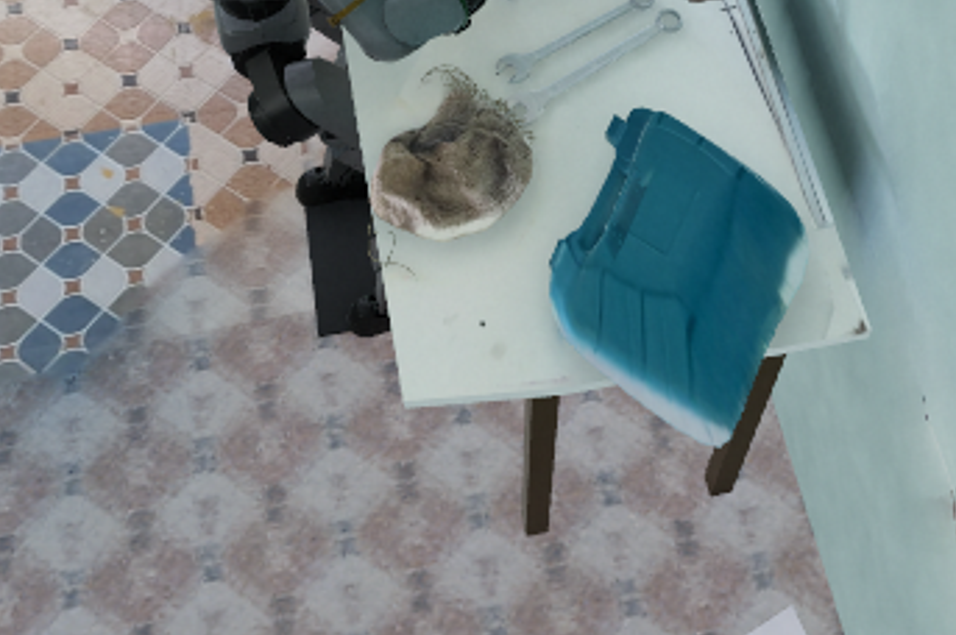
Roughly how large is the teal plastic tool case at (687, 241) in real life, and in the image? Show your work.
Physical span ≈ 28.7 cm
Opposite edges: (621, 389), (728, 153)
Span in the image = sqrt((728 - 621)^2 + (389 - 153)^2) = 259 px
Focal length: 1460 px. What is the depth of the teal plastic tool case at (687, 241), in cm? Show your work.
Distance from the camera = focal length * physical span / span in the image = 1460 * 28.7 / 259 = 161.8 cm
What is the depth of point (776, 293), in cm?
156.9
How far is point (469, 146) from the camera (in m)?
1.661
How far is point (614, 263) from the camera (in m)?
1.534
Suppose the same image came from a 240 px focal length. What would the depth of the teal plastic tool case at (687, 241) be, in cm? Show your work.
Distance from the camera = focal length * physical span / span in the image = 240 * 28.7 / 259 = 26.6 cm
